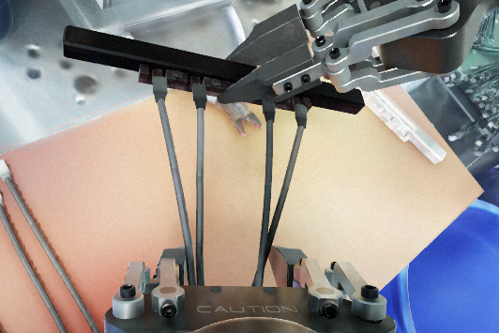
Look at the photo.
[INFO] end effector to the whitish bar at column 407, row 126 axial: 0.194 m.
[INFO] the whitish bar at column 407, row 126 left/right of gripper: Right.
